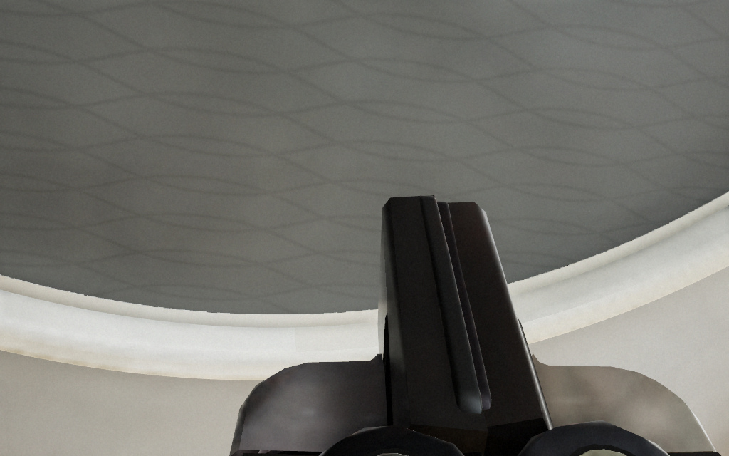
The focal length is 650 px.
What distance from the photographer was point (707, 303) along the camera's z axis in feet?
0.752

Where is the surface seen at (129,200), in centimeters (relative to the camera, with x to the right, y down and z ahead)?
(-5.9, -0.7, 16.4)

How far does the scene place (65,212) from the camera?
163 mm

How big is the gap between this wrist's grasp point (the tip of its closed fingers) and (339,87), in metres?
0.085

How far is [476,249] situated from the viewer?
0.223 ft

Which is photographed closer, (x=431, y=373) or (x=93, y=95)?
(x=431, y=373)

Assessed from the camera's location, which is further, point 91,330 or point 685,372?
point 685,372

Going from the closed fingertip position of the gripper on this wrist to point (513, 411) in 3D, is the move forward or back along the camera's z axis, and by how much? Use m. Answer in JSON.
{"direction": "back", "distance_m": 0.036}

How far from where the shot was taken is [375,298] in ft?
0.609

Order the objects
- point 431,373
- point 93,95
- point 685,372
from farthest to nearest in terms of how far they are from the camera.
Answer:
point 685,372 → point 93,95 → point 431,373

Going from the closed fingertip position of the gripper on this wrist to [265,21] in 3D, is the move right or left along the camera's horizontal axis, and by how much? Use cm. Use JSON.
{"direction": "left", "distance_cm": 3.1}

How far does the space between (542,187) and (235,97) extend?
8.5 centimetres

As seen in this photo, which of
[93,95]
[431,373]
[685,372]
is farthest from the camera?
[685,372]

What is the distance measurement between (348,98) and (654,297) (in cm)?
10.3

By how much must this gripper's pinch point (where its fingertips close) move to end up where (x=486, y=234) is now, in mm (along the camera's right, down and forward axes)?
(5, -5, -14)

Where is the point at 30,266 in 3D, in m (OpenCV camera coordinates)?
(-0.086, 0.010, 0.168)

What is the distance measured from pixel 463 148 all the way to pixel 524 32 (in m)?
0.032

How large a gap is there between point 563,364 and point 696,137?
0.094 metres

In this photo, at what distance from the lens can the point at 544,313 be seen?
18.2 cm

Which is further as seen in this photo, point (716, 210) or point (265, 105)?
point (716, 210)

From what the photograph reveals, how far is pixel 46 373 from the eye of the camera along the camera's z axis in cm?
20.6

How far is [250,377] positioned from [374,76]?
0.086 metres

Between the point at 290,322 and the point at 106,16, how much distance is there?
0.091 meters

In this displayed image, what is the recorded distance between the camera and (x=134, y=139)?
157 mm

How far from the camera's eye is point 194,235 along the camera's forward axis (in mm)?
170

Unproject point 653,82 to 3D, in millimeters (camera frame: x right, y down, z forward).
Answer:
(75, -38, 169)

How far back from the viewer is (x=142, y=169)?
0.161 meters
